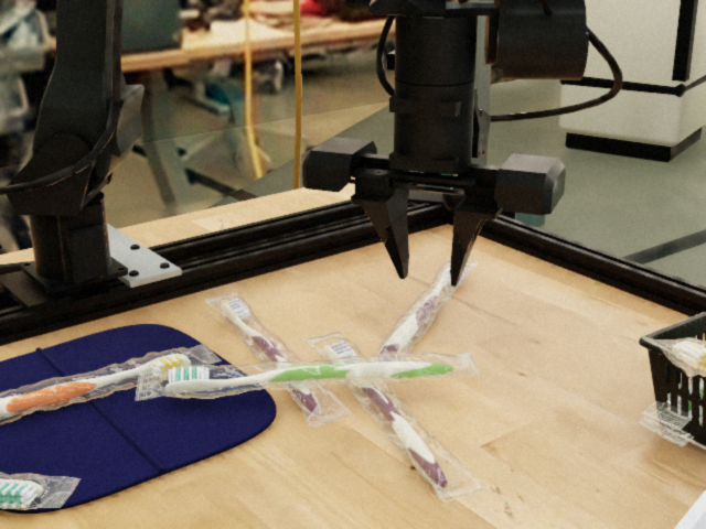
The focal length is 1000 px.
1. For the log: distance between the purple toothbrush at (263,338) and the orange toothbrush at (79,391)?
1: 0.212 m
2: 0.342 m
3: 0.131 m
3
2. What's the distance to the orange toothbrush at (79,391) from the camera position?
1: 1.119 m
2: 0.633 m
2
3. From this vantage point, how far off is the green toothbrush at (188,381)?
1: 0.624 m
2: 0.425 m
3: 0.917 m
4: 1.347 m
1
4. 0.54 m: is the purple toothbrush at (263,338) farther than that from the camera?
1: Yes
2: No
1
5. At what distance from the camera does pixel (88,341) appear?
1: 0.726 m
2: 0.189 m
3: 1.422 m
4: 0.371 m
1
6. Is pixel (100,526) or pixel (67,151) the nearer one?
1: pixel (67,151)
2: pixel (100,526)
2
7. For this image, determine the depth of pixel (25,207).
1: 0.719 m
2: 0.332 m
1
